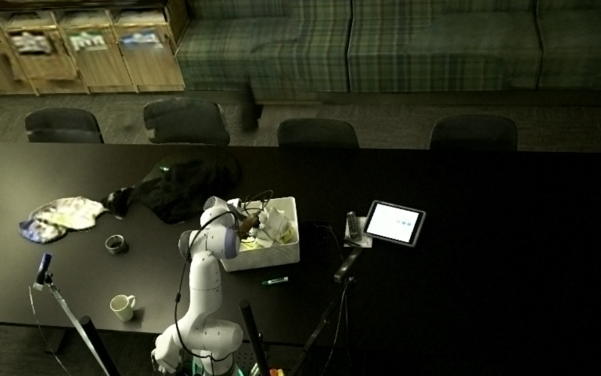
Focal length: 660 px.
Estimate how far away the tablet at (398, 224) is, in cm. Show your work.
True size ≈ 26.7 cm
Edges: (367, 216), (420, 230)
Apparent size = √((420 - 367)² + (230 - 216)²) = 55 px
Distance from the camera = focal length × true size / apparent size = 660 × 26.7 / 55 = 320.4 cm
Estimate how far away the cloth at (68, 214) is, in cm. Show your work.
True size ≈ 37.7 cm
Edges: (29, 214), (102, 214)
Apparent size = 102 - 29 = 73 px
Distance from the camera = focal length × true size / apparent size = 660 × 37.7 / 73 = 340.8 cm
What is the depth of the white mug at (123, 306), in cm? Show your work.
True size ≈ 11.6 cm
Edges: (123, 295), (123, 320)
Apparent size = 320 - 295 = 25 px
Distance from the camera = focal length × true size / apparent size = 660 × 11.6 / 25 = 306.2 cm
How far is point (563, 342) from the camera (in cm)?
269.0
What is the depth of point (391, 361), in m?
3.516
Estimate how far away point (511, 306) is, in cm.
283.1
